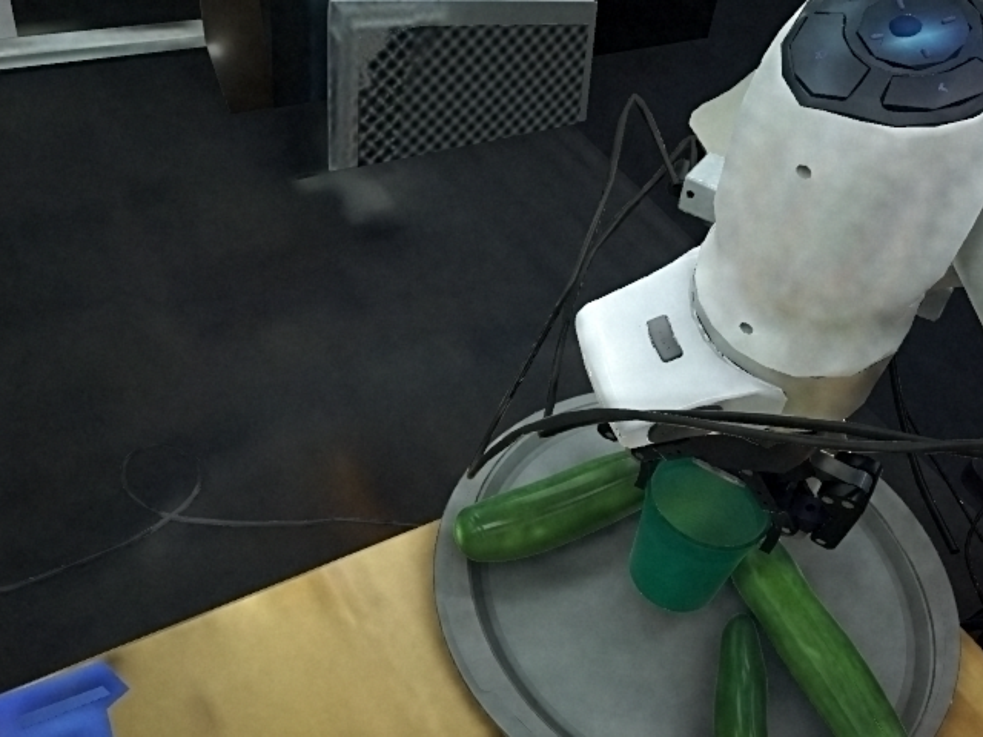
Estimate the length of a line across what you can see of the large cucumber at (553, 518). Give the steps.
Real size ≈ 4.4 cm
Edges: (539, 480), (563, 545)
Size in pixels = √((563 − 539)² + (545 − 480)²) = 69 px
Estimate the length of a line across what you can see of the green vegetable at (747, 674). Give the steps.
Real size ≈ 2.8 cm
Edges: (717, 674), (766, 674)
Size in pixels = 766 − 717 = 49 px
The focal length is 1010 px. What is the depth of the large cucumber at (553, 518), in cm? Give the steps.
Depth = focal length × real size ÷ size in pixels = 1010 × 4.4 ÷ 69 = 64.4 cm
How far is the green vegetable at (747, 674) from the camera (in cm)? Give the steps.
Depth = focal length × real size ÷ size in pixels = 1010 × 2.8 ÷ 49 = 57.7 cm
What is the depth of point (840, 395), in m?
0.402
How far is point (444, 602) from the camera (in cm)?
61.4
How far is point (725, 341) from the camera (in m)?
0.397
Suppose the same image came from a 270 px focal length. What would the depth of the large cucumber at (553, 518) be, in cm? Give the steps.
Depth = focal length × real size ÷ size in pixels = 270 × 4.4 ÷ 69 = 17.2 cm
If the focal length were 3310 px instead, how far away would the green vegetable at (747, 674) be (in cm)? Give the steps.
Depth = focal length × real size ÷ size in pixels = 3310 × 2.8 ÷ 49 = 189.1 cm
